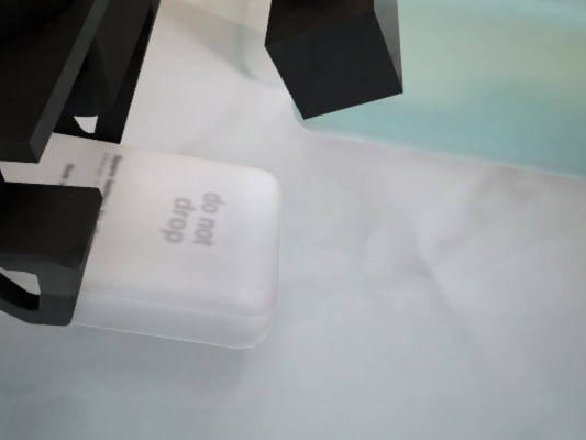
[request] What's the spatial distance between the surface at (186, 299) and the surface at (288, 15), in m? Leave out the unit.
[reply] 0.099
[request] What's the spatial distance between the surface at (63, 11) and the surface at (64, 274), in m? Leave out the unit.
[reply] 0.060
[request] What's the spatial distance between the surface at (92, 292) and the surface at (418, 87), in m? Leave out the unit.
[reply] 0.181
[request] What's the depth of the surface at (296, 3) in this frame, in m? Leave out the unit.
[reply] 0.135
[request] Let me know the depth of the surface at (418, 87). [m] Leave out the unit.
[reply] 0.294
[request] What depth would a depth sensor at the camera report for the surface at (63, 11), in m? Leave out the unit.
[reply] 0.140
[request] farther from camera: the surface at (186, 299) than the surface at (64, 274)? Reply YES or NO.
[reply] YES
